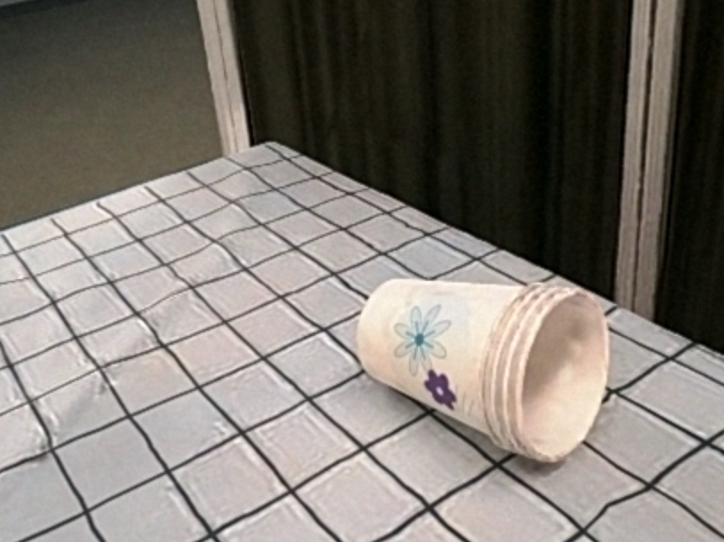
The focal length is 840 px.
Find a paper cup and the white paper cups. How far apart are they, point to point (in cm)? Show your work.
Paper cup: pixel (568, 340), depth ≈ 38.3 cm
White paper cups: pixel (410, 338), depth ≈ 37.2 cm
Difference in the image plane ≈ 7.3 cm
Depth difference = 38.3 - 37.2 = 1.1 cm
Distance = sqrt(difference in the image plane^2 + depth difference^2) = sqrt(7.3^2 + 1.1^2) = 7.4 cm
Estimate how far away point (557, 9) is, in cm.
83.9
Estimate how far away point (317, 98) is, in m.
0.972
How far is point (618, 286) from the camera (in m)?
0.943
